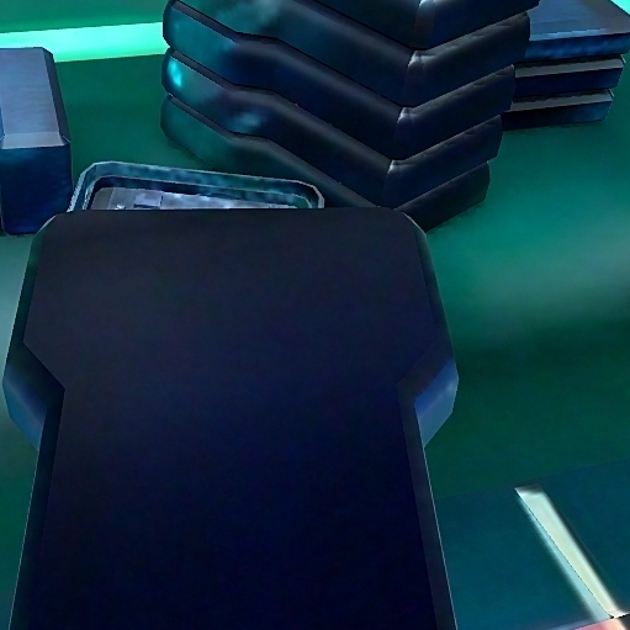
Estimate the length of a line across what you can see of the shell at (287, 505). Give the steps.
Real size ≈ 7.5 cm
Edges: (29, 505), (433, 505)
Size in the image = 433 - 29 = 404 px
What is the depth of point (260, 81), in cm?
45.0
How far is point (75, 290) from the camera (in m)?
0.233
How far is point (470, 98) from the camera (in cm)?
42.6
